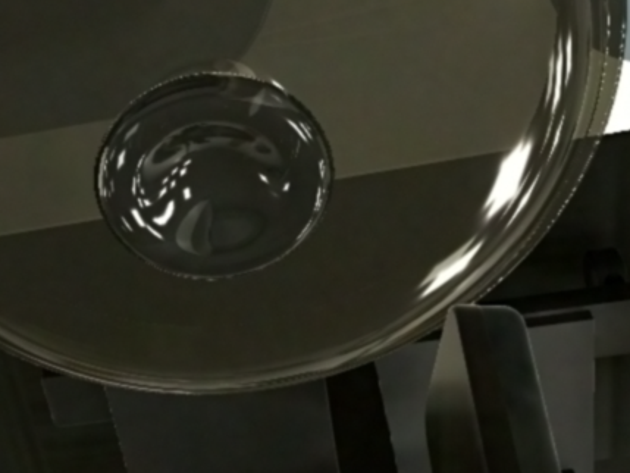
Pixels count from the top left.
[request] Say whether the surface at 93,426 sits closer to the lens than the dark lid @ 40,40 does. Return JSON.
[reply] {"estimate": false}
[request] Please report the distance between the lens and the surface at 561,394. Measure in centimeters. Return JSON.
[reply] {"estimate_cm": 123.9}
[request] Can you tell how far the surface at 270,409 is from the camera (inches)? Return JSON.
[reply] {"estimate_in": 48.0}
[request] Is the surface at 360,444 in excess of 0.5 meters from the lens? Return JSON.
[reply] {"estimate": true}
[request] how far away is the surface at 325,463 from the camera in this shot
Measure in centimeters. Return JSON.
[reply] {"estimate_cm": 126.7}
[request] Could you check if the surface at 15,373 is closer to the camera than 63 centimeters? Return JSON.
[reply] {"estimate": false}
